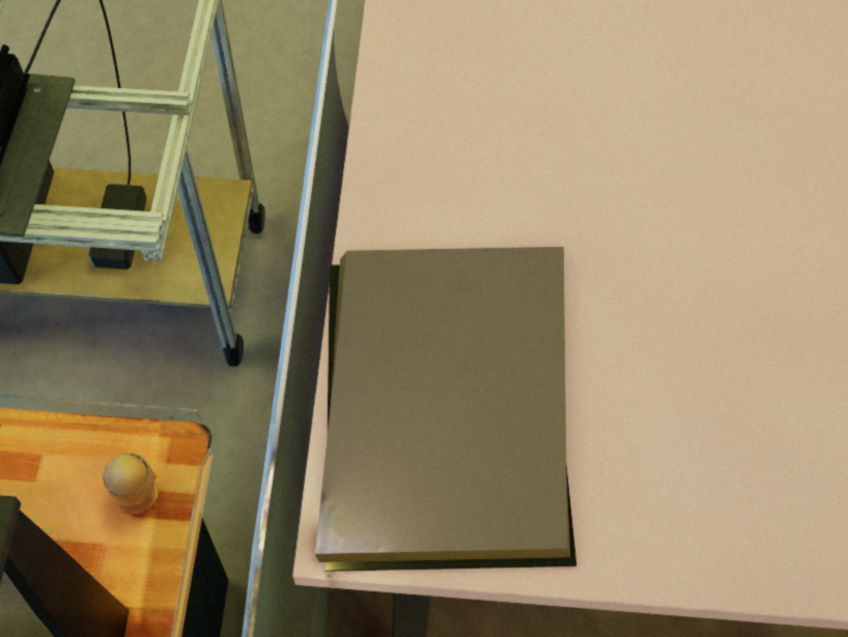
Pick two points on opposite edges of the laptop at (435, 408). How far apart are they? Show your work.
Real span ≈ 21.2 cm
Edges: (327, 411), (565, 406)
Span in the image = sqrt((565 - 327)^2 + (411 - 406)^2) = 238 px
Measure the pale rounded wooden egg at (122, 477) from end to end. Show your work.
Real span ≈ 4.1 cm
Edges: (110, 490), (140, 459)
Span in the image = sqrt((140 - 110)^2 + (490 - 459)^2) = 43 px
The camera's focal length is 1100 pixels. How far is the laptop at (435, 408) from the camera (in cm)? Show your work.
Distance from the camera = focal length * real span / span in the image = 1100 * 21.2 / 238 = 98.0 cm
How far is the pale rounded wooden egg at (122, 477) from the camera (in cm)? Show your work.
Distance from the camera = focal length * real span / span in the image = 1100 * 4.1 / 43 = 104.9 cm
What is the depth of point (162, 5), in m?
2.209
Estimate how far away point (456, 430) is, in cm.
96.7
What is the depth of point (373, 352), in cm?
100.6
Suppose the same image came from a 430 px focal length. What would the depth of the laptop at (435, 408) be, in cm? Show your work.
Distance from the camera = focal length * real span / span in the image = 430 * 21.2 / 238 = 38.3 cm
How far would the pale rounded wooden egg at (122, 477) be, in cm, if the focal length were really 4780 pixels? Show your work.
Distance from the camera = focal length * real span / span in the image = 4780 * 4.1 / 43 = 455.8 cm
